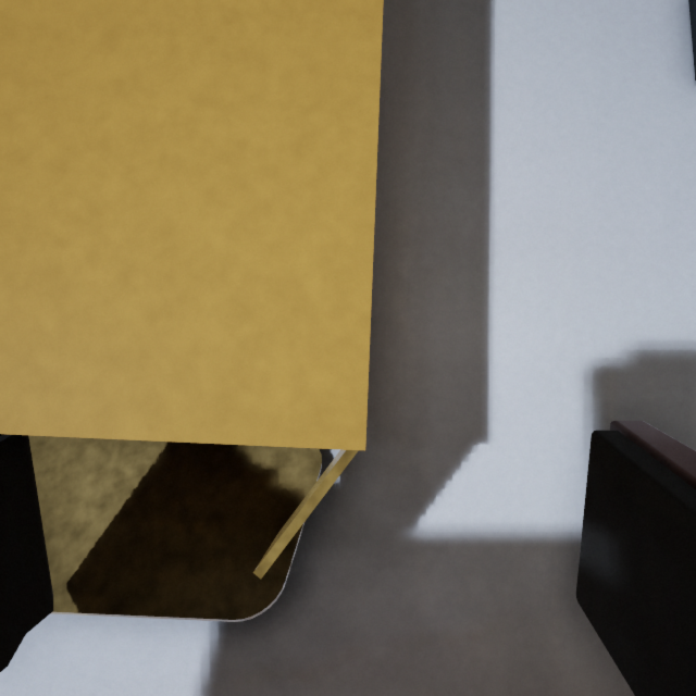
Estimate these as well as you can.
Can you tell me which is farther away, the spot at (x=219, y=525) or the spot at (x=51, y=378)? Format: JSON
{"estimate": "spot at (x=219, y=525)"}
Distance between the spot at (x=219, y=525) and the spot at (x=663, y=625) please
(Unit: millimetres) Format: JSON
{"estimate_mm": 65}
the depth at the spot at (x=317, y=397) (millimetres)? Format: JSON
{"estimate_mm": 66}
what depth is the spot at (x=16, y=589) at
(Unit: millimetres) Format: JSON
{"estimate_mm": 70}
